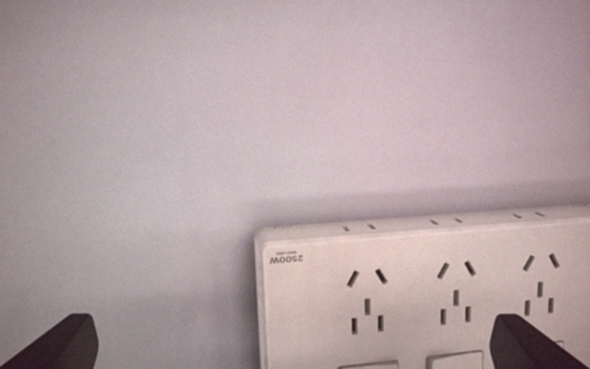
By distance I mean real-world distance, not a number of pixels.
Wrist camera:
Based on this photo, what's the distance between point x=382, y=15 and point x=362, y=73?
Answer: 2.8 centimeters
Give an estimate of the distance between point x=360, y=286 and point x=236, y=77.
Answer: 11.1 centimeters
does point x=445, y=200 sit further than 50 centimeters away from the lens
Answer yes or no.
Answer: no
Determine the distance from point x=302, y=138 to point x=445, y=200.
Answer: 8.1 centimeters
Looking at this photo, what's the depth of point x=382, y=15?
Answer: 23.4 centimeters
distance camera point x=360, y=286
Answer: 22.9 centimeters
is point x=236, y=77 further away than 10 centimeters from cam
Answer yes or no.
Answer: yes
